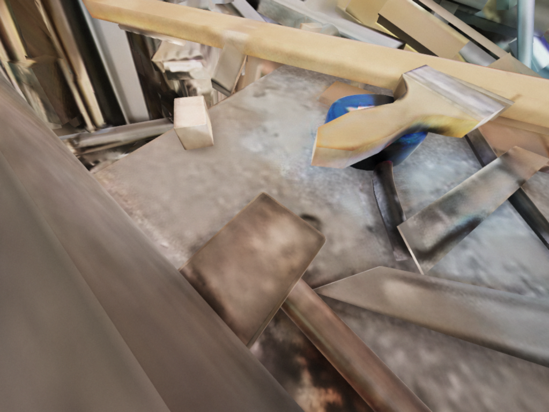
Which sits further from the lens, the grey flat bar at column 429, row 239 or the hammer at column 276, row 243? the grey flat bar
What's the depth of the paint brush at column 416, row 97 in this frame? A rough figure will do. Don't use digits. twelve centimetres
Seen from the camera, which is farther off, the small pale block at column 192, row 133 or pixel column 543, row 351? the small pale block at column 192, row 133
